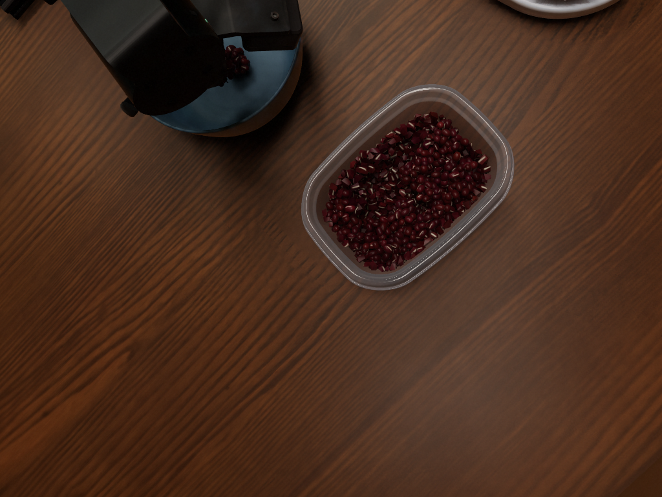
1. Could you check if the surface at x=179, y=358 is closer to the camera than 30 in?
Yep.
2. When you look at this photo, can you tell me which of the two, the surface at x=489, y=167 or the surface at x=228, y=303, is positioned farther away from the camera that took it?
The surface at x=228, y=303 is further.
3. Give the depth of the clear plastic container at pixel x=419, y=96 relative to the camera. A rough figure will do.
It's 16 in away.
